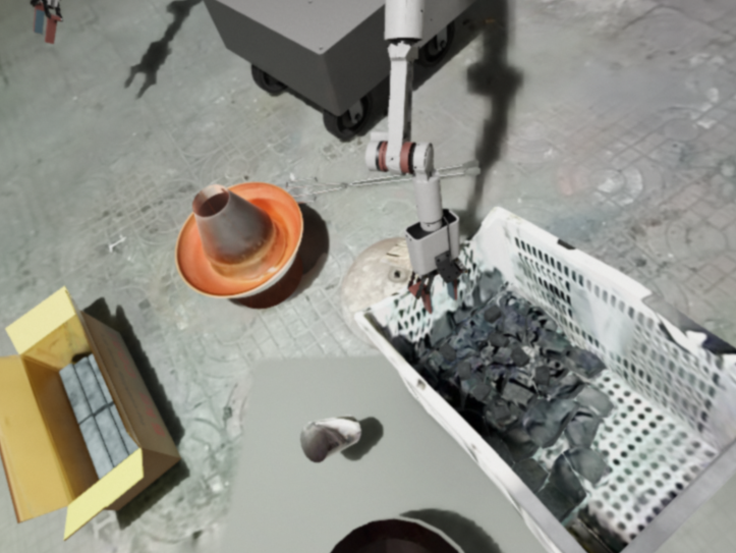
range to the orange hot pot @ (264,226):
1067 mm.
distance between the big charcoal chunk @ (590,465) and the open cardboard box @ (30,436):
1096 mm.
3D distance between the white plastic crate @ (653,462) and the orange hot pot @ (264,226):
861 mm.
sensor-to-spot at pixel (453,294) distance:
902 mm.
the white plastic crate @ (653,462) distance to camera:
851 mm.
camera-to-light grey bar @ (86,367) distance:
1188 mm.
camera-to-spot at pixel (516,260) distance:
989 mm.
